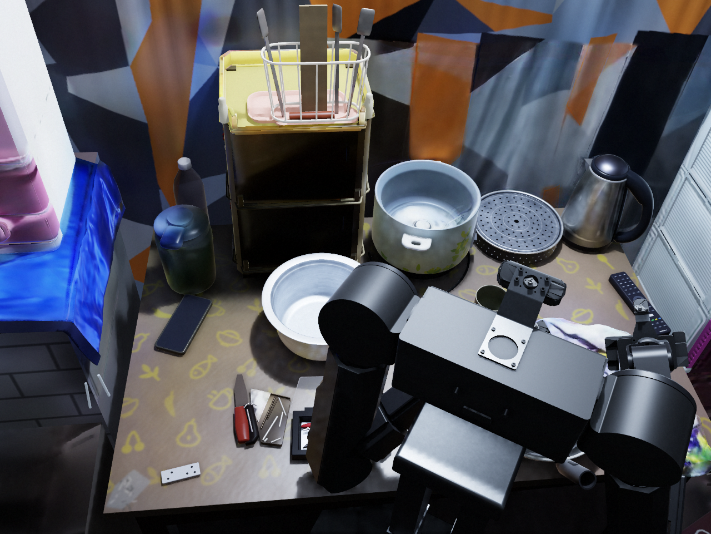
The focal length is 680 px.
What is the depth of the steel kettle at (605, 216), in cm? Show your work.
Physical size: about 23.2 cm
Opposite edges: (593, 248), (628, 164)
Size in pixels = sqrt((628 - 593)^2 + (248 - 164)^2) = 91 px
Depth = focal length * physical size / size in pixels = 680 * 23.2 / 91 = 173.4 cm
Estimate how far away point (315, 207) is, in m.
1.508
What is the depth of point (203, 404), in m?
1.415
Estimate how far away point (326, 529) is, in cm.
172.8
